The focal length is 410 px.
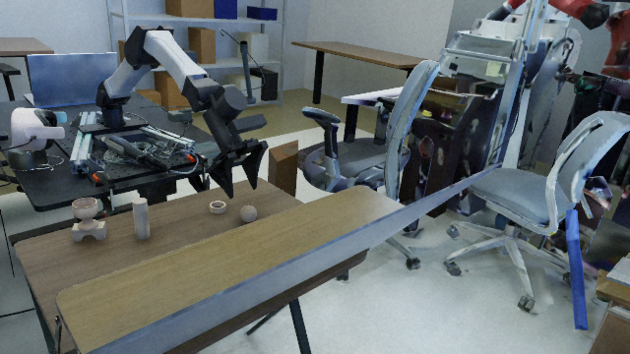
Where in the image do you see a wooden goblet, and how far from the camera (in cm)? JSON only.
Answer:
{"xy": [86, 212], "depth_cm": 85.0}

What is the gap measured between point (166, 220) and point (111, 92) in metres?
0.491

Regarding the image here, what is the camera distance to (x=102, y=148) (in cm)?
126.8

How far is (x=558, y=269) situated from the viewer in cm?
215.1

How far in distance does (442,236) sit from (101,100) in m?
1.870

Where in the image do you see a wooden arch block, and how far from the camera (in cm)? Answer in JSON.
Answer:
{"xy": [97, 232], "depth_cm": 88.4}

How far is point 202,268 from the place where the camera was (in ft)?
2.047

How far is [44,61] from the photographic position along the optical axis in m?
1.516

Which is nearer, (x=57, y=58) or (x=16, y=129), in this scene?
(x=16, y=129)

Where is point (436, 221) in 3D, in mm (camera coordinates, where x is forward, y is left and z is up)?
(2520, -747, -275)

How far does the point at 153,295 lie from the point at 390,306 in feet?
4.629

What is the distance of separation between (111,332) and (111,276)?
0.111 metres

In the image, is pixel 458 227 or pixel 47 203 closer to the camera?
pixel 47 203

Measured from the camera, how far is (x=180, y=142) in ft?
4.159

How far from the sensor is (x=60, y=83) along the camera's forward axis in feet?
5.234

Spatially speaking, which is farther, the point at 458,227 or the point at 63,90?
the point at 458,227

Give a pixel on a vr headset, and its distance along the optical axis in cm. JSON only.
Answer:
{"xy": [28, 120], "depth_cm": 104.9}

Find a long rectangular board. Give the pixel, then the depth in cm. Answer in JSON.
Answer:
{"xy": [155, 331], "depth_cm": 38.2}

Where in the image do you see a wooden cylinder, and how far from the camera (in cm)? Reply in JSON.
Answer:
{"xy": [141, 234], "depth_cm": 90.0}

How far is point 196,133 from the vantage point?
4.941 feet

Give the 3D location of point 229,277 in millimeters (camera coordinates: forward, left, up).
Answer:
(611, 127, -150)

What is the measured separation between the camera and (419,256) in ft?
7.109
